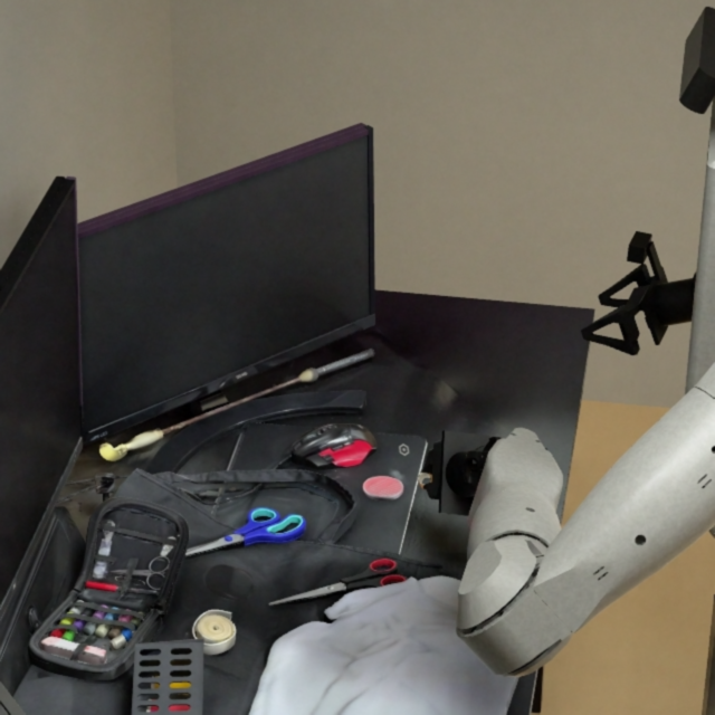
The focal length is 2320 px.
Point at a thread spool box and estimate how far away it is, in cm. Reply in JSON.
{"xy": [184, 659], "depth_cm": 265.9}
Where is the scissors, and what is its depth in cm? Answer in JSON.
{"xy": [351, 584], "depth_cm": 291.1}
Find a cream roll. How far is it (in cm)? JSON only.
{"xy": [220, 628], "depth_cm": 279.1}
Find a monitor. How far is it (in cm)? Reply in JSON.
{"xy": [162, 336], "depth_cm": 305.1}
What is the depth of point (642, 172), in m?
4.399
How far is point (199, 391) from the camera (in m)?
3.130
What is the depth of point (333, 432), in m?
3.150
